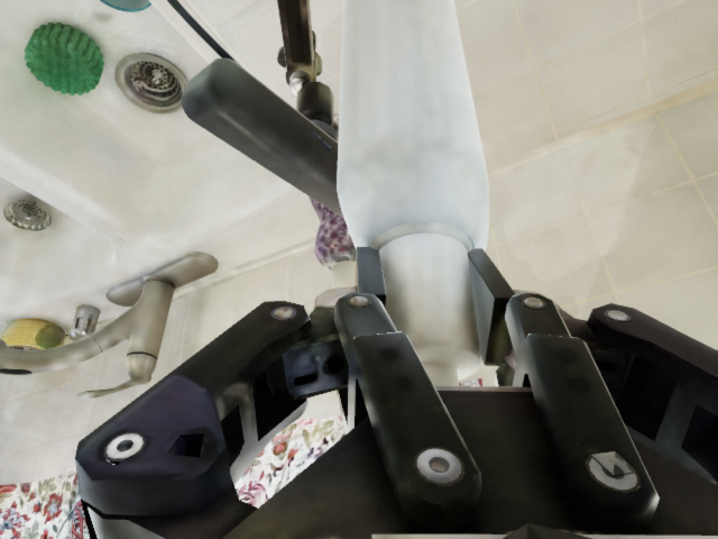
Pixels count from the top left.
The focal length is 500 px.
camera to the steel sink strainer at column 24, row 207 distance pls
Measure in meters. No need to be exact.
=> 1.02 meters
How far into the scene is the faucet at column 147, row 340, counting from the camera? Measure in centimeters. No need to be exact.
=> 82 centimeters
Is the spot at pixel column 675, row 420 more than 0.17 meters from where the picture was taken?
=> no
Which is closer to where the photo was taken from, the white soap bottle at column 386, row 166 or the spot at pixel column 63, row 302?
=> the white soap bottle at column 386, row 166
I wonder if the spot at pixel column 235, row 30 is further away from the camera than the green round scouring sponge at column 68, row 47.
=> no
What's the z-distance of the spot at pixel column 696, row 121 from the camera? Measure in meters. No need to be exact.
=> 0.59 meters
